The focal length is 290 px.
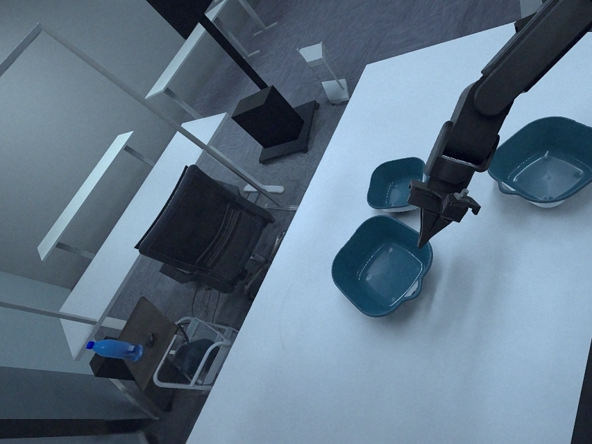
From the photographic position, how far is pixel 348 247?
2.409 ft

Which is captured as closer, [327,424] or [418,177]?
[327,424]

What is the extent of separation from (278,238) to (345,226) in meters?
1.24

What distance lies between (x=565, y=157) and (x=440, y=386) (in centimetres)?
53.1

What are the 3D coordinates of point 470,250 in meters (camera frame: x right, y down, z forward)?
(0.378, 0.062, 0.606)

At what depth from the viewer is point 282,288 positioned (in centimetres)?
90.8

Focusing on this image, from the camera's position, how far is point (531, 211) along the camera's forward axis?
563 millimetres

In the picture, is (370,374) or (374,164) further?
(374,164)

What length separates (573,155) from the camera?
0.55m

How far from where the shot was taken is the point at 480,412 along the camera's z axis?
18.76 inches

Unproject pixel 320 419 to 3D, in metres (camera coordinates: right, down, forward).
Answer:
(0.058, 0.437, 0.648)

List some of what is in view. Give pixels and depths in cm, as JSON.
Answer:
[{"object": "office chair", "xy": [187, 224], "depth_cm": 141.2}, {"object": "white trolley", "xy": [148, 361], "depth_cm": 140.1}, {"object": "water bottle", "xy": [121, 352], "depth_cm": 141.6}]

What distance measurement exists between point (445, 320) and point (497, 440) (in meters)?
0.20

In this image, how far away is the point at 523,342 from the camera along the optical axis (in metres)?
0.48

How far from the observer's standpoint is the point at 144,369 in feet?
4.57

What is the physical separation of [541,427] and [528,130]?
544 millimetres

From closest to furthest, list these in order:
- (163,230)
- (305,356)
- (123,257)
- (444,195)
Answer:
(444,195) < (305,356) < (163,230) < (123,257)

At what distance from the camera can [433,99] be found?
0.88m
